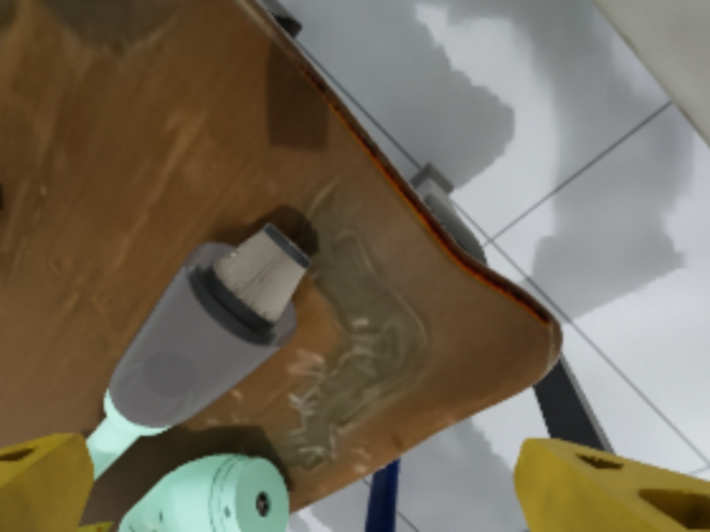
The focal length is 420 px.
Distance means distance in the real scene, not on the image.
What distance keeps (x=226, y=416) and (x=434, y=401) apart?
0.171 metres

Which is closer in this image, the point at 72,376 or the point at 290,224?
the point at 290,224

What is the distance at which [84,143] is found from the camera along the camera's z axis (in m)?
0.278

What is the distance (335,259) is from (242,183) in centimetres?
7.8

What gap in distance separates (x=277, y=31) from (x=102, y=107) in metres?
0.129

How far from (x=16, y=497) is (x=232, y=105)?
0.240m

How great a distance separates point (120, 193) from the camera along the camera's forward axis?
0.286m

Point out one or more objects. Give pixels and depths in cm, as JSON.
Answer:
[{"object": "smoky clear dust cup", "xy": [143, 396], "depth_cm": 24.8}]

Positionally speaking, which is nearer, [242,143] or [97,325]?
[242,143]

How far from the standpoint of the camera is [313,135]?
25.6cm

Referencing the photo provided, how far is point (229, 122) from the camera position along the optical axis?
0.260 meters

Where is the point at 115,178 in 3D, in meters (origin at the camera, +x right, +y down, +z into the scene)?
(-0.172, -0.063, 0.283)

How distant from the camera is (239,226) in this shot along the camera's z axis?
0.922ft

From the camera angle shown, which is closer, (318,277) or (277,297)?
(277,297)

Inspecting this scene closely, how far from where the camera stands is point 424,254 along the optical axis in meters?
0.269

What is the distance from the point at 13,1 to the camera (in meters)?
0.254

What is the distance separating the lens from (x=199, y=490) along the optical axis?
0.956 ft

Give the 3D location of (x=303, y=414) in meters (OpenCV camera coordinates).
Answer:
(-0.043, 0.118, 0.324)
